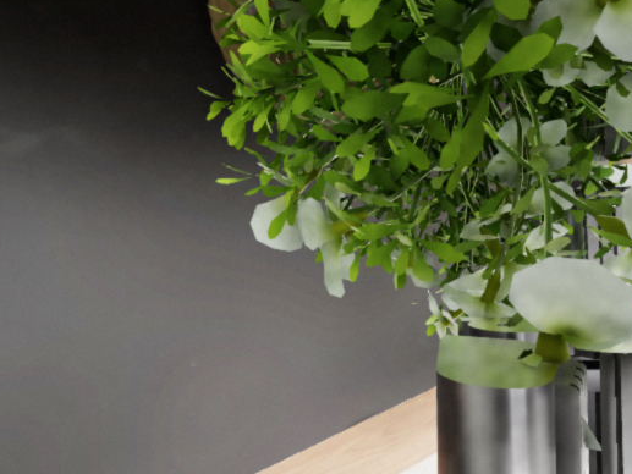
true distance the point at column 457, row 340 to the point at column 395, row 1 (inches): 2
the point at column 61, row 470 minus the point at column 395, row 1 depth (inches): 7
the point at column 466, row 332 depth from viewpoint (inches): 3
lens-to-point at column 180, row 302 distance (inches): 9
depth order the point at column 44, row 352 vs the point at column 457, row 340 - farther: point at column 44, row 352
straight-line distance the point at column 466, row 332 to the point at column 44, row 352 (inches): 8
the point at column 404, row 103 camera range (inches): 2
